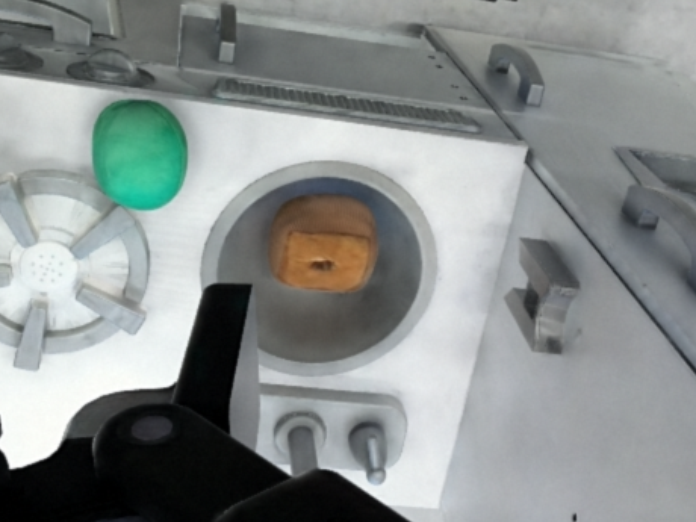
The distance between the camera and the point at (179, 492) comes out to 10 cm.
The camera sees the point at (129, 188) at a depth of 66 cm.
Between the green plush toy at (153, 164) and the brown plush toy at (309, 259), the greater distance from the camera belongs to the brown plush toy.
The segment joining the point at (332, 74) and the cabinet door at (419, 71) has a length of 10 cm.
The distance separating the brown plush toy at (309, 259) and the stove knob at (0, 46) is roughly 25 cm.
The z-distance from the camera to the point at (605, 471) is 58 cm.
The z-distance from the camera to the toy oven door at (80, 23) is 78 cm.
